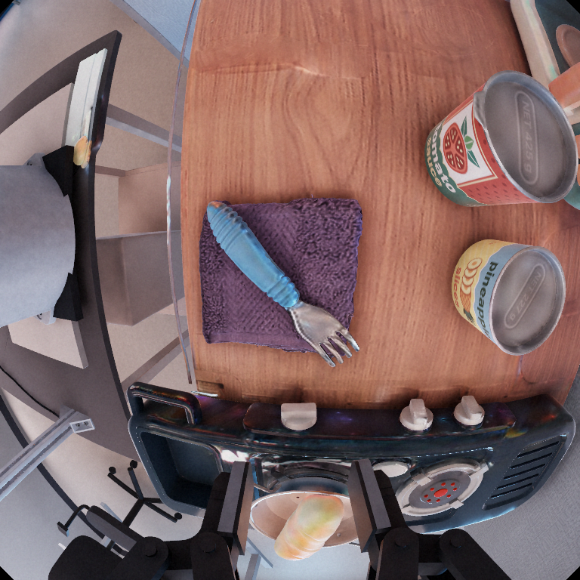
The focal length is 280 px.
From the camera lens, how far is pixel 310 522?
12.6 cm

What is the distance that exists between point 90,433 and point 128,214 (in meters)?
0.70

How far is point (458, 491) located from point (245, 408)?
211mm

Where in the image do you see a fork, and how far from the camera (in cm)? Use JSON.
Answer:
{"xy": [304, 321], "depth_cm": 17.7}

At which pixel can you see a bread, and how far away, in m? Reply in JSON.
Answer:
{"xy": [314, 519], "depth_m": 0.125}

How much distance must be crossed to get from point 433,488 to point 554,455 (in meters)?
0.15

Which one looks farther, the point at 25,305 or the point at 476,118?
the point at 25,305

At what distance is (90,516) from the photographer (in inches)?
37.59

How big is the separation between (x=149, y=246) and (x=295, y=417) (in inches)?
18.55

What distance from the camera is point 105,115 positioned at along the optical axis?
7.47 inches

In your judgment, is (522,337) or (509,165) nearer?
(509,165)

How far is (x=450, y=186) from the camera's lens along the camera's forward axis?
141mm

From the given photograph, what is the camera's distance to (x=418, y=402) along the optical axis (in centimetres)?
18.3

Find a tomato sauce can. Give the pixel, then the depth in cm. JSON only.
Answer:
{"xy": [478, 161], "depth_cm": 9.7}

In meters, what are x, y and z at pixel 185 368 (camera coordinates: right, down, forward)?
(-0.445, 0.335, 1.084)

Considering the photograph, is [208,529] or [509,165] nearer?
[208,529]

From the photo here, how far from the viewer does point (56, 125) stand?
180 millimetres

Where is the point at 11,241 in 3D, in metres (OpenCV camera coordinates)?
(-0.218, -0.038, 0.135)

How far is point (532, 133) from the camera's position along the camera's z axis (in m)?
0.08

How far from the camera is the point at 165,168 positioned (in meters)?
0.72
